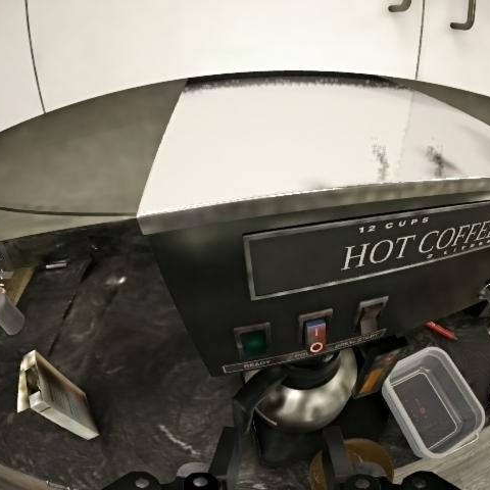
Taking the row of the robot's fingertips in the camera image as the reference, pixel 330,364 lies above it.
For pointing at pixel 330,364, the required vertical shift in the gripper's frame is down.
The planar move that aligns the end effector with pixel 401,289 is 2.3 in right and 2.9 in up.
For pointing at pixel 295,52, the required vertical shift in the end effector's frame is up.
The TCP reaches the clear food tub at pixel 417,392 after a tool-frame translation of 9.5 in right, 5.8 in down and 13.0 in forward.
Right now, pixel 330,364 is 8.3 in from the gripper tips.
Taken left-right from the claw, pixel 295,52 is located 0.5 in right.
